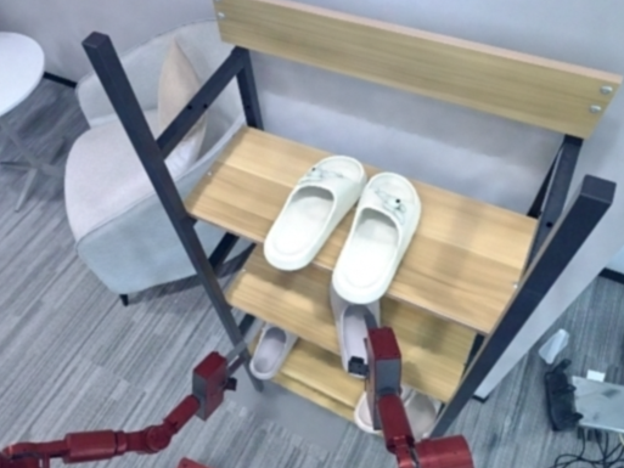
Query: How much further away from here is the translucent whitish slab at x=552, y=349 than the spot at pixel x=321, y=185? Answer in feet. Round it.
Result: 3 ft
Query: So is the spot at pixel x=172, y=100 further from the camera than 2.1 ft, would you say?
Result: yes
Query: So how far away from us is the spot at pixel x=597, y=356 in this picture? Answer in feet. Round it.
Result: 6 ft
Query: From where the camera stands, is the router at x=600, y=405 or the shoe rack at x=455, y=298 closer?
Result: the shoe rack
Query: Give the depth of the grey slipper at x=266, y=357 relative to the camera. Answer in feet. Round it.
Result: 5 ft
Query: What's nearer the camera in this picture, the spot at pixel x=375, y=463 or the white slipper at x=318, y=197?
Result: the white slipper at x=318, y=197
